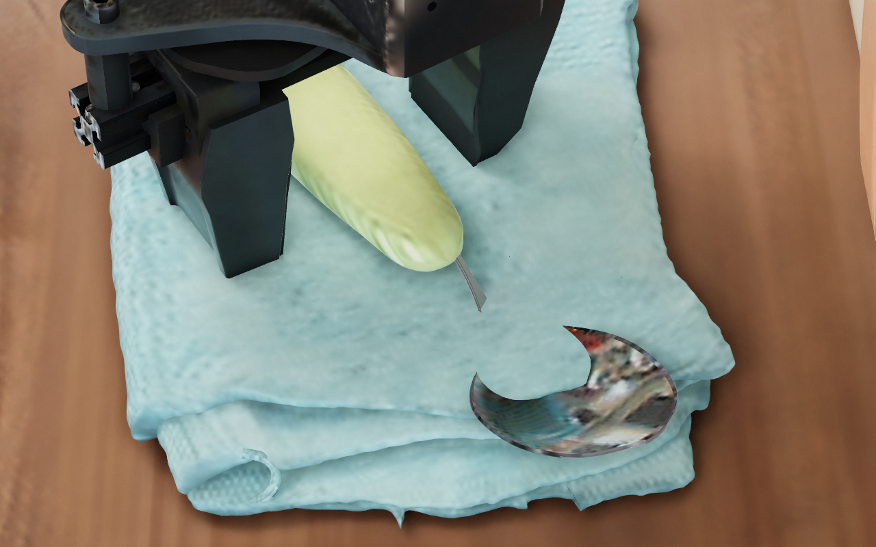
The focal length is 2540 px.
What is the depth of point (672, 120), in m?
0.480
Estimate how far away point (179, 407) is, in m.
0.421
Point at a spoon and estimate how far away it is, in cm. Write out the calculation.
Location: (332, 124)
Edges: (351, 227), (424, 163)
Apparent size = √((424 − 351)² + (227 − 163)²) = 97 px
Physical size ≈ 1.7 cm
Distance from the camera = focal length × physical size / apparent size = 2540 × 1.7 / 97 = 44.5 cm
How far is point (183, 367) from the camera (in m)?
0.425
